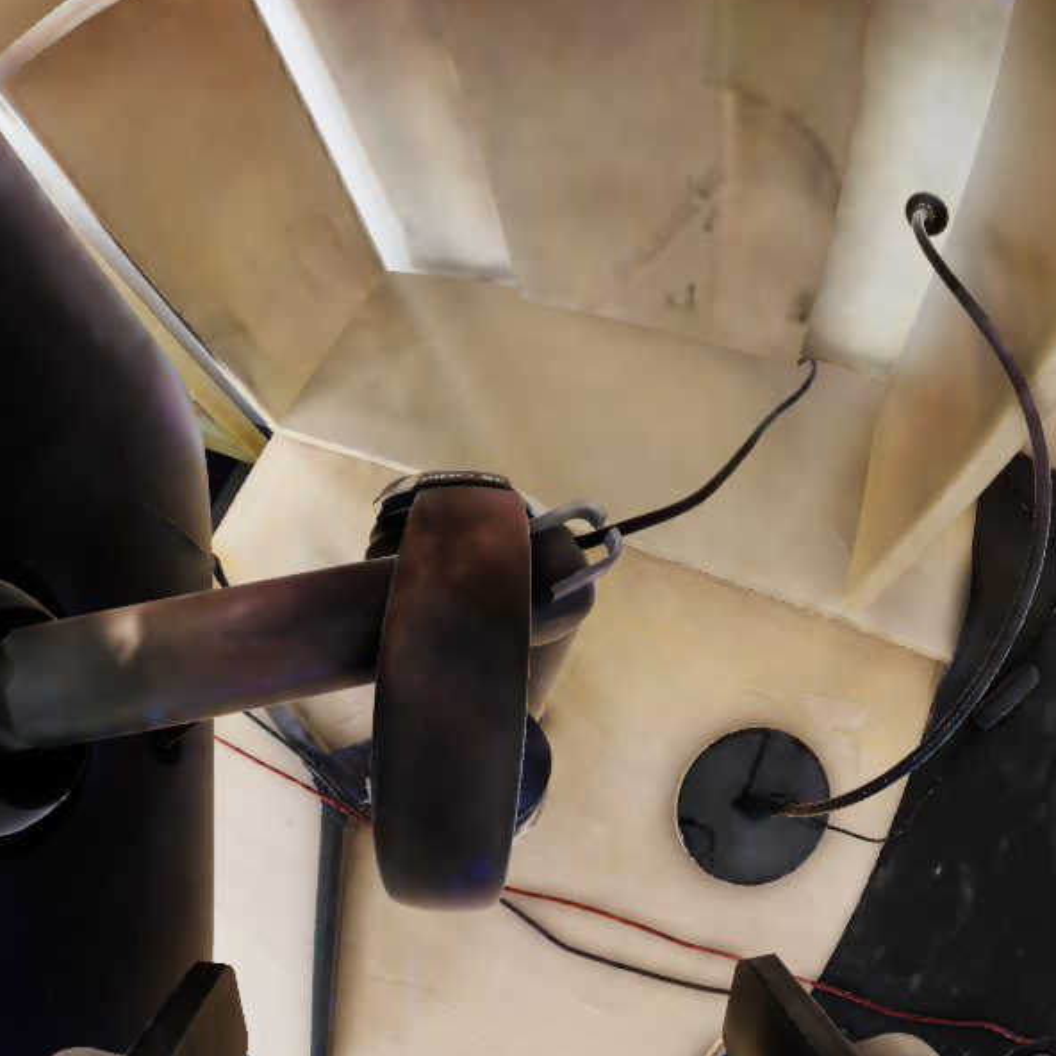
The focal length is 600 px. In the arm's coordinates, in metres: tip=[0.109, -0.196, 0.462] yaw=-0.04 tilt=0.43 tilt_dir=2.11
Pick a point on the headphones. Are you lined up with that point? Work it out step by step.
Headphones: at (437, 660)
Spot straight below the gripper: (590, 841)
Error right in the picture ≈ -0.026 m
Error up in the picture ≈ 0.077 m
Picture right, in the arm's axes = (cos(yaw), sin(yaw)) = (cos(-0.04), sin(-0.04)) = (0.999, -0.040)
Picture up, in the arm's axes = (-sin(yaw), cos(yaw)) = (0.040, 0.999)
Move = error right × picture right + error up × picture up = -0.026 × (0.999, -0.040) + 0.077 × (0.040, 0.999) = (-0.023, 0.078) m
Goal = tip + move = (0.109, -0.196) + (-0.023, 0.078) = (0.086, -0.118) m
Distance to move = √((-0.023)² + 0.078²) = 0.081 m
Lined up (within 0.02 m)? 0.081 ≥ 0.02, so no
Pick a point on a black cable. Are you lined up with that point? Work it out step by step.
Black cable: at (641, 521)
Spot straight below the gripper: (590, 841)
Error right in the picture ≈ 0.040 m
Error up in the picture ≈ 0.142 m
Picture right, in the arm's axes = (cos(yaw), sin(yaw)) = (cos(-0.04), sin(-0.04)) = (0.999, -0.040)
Picture up, in the arm's axes = (-sin(yaw), cos(yaw)) = (0.040, 0.999)
Move = error right × picture right + error up × picture up = 0.040 × (0.999, -0.040) + 0.142 × (0.040, 0.999) = (0.046, 0.140) m
Goal = tip + move = (0.109, -0.196) + (0.046, 0.140) = (0.155, -0.056) m
Distance to move = √(0.046² + 0.140²) = 0.147 m
Lined up (within 0.02 m)? 0.147 ≥ 0.02, so no
